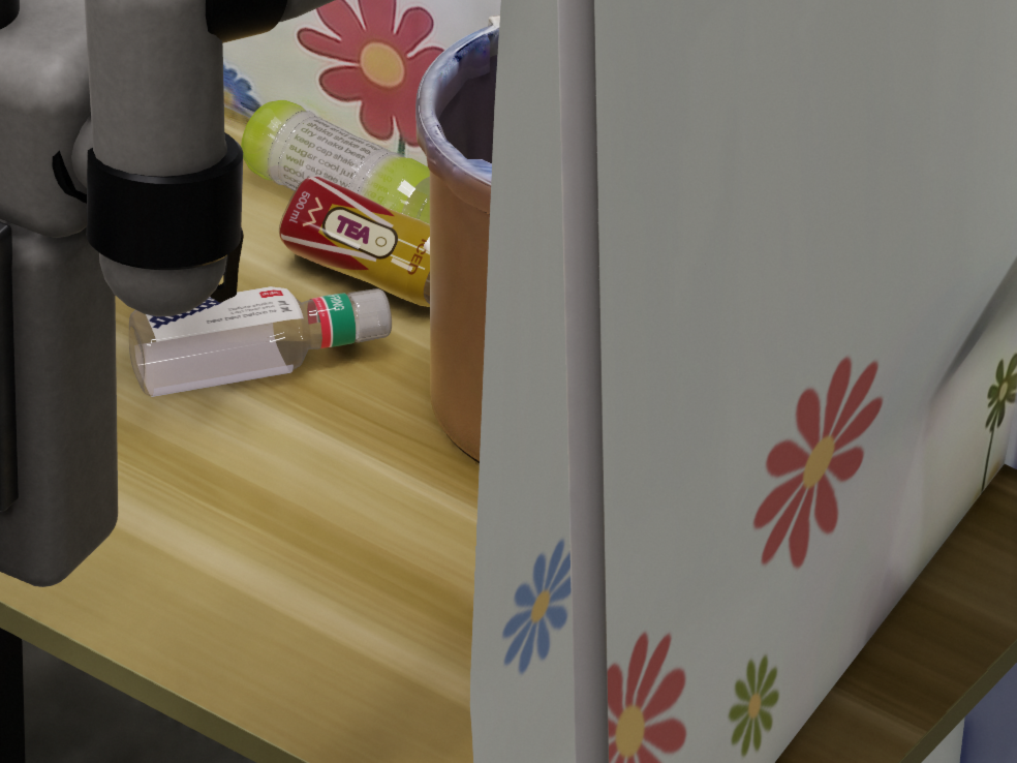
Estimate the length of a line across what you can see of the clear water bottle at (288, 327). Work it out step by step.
Actual size ~ 20.2 cm
Endpoints: (130, 355), (390, 310)
Size in pixels = sqrt((390 - 130)**2 + (355 - 310)**2) = 264 px
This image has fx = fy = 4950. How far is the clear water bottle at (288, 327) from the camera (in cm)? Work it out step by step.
Distance from the camera = focal length * actual size / size in pixels = 4950 * 20.2 / 264 = 378.8 cm
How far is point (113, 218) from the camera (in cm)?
302.3
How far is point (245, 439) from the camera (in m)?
3.71
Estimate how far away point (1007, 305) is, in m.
3.57
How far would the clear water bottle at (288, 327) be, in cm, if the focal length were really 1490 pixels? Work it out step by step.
Distance from the camera = focal length * actual size / size in pixels = 1490 * 20.2 / 264 = 114.0 cm
